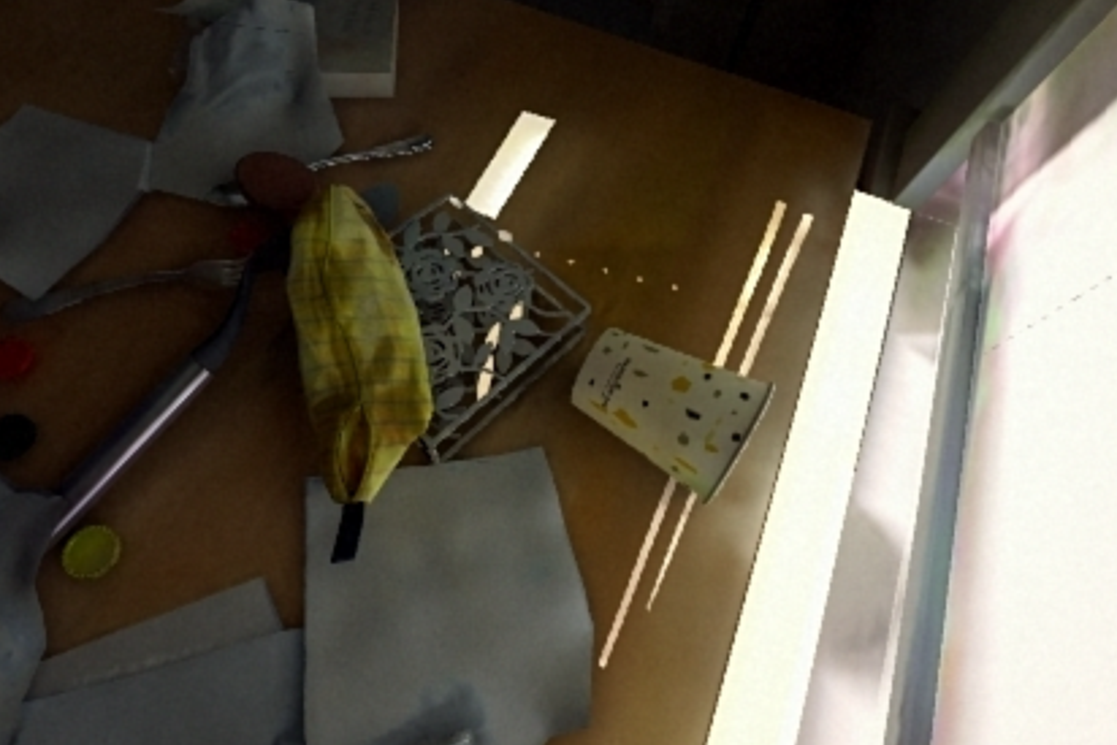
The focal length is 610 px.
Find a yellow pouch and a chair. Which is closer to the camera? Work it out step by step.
Yellow pouch: at (334, 293), depth ≈ 37.7 cm
Chair: at (665, 17), depth ≈ 104.0 cm
Comparison: 37.7 < 104.0
Closer to the camera: yellow pouch
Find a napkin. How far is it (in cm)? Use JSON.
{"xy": [71, 193], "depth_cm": 50.7}
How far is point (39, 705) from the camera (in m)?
0.34
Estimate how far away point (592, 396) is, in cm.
39.5
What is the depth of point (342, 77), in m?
0.56
